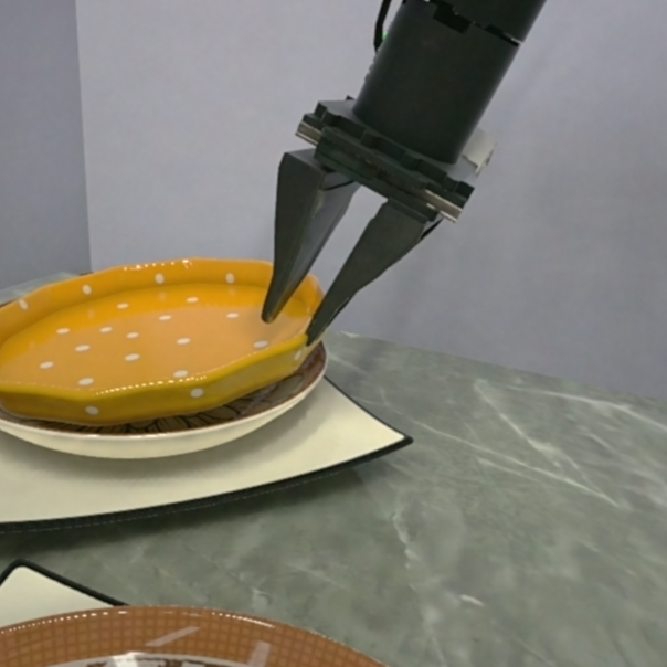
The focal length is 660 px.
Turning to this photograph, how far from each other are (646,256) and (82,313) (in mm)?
399

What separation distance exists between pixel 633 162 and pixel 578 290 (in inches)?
3.93

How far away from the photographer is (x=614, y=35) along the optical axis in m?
0.46

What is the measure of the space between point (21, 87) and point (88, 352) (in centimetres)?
30.1

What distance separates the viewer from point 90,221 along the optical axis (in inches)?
25.08

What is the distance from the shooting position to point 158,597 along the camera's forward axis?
25.2 cm

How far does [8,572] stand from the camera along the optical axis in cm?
21.4

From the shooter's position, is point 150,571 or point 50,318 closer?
point 150,571

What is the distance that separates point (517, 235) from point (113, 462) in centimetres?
35.4

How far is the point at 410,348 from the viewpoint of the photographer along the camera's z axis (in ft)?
1.70

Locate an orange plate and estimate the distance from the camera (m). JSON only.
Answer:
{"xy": [113, 366], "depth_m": 0.336}

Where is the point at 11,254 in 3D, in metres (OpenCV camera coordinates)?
(-0.277, -0.068, 0.560)

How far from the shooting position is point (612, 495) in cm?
35.3

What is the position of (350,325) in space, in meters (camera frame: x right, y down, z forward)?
(0.015, -0.007, 0.606)

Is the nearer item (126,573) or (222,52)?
(126,573)

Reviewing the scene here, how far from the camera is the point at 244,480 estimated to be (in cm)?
29.9

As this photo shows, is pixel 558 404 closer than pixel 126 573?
No

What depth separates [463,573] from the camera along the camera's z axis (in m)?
0.28
